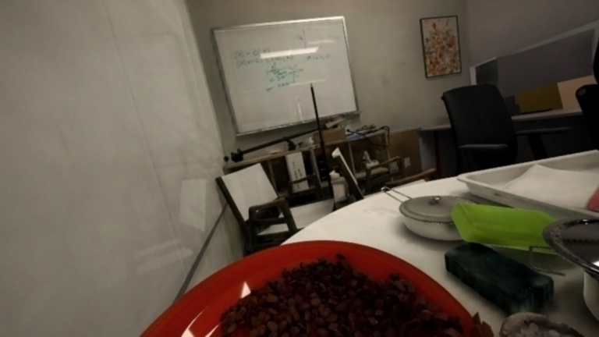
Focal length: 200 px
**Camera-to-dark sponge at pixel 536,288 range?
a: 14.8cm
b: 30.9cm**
a

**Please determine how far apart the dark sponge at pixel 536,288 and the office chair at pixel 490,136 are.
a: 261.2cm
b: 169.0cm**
b

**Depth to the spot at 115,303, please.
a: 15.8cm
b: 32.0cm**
b

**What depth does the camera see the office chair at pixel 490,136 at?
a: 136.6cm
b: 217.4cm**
a

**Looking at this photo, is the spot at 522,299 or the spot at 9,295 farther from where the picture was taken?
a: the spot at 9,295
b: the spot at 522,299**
a

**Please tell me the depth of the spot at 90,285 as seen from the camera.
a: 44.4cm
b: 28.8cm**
b

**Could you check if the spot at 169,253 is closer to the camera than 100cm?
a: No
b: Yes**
b

